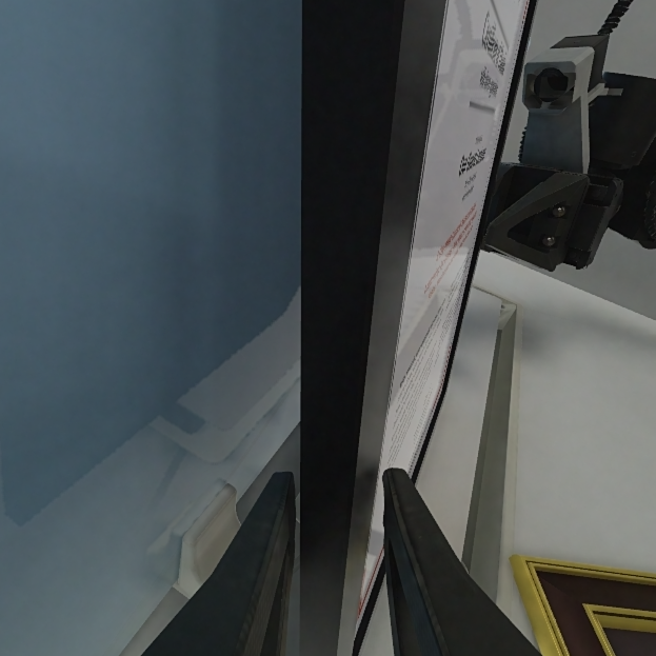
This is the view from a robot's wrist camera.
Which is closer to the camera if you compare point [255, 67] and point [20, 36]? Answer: point [20, 36]
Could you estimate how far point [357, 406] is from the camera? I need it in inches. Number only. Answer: 2.4
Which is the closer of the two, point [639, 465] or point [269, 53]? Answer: point [269, 53]
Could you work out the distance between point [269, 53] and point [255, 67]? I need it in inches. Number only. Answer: 0.2
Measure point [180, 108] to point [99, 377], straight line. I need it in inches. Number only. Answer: 1.9
